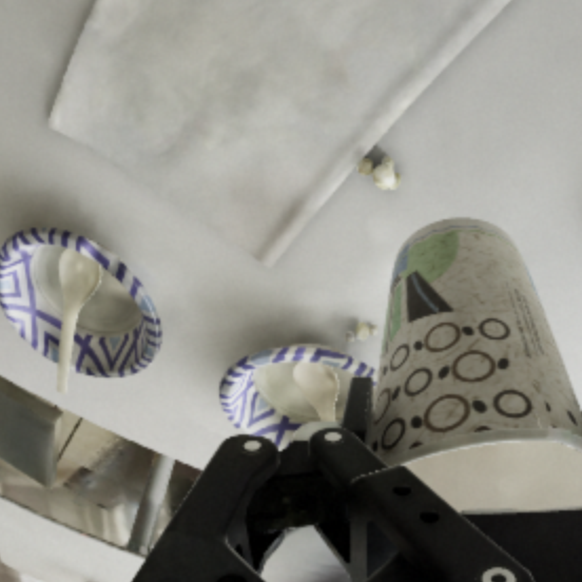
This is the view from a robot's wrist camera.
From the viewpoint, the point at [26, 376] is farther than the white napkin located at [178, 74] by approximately 0.235 m.
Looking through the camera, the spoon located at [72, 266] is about 0.373 m away.
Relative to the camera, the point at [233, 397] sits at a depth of 0.401 m.
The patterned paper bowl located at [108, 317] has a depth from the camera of 0.412 m.
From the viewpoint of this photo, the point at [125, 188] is 0.327 m away.
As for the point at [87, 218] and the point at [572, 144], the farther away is the point at [87, 218].
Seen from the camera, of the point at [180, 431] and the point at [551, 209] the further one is the point at [180, 431].
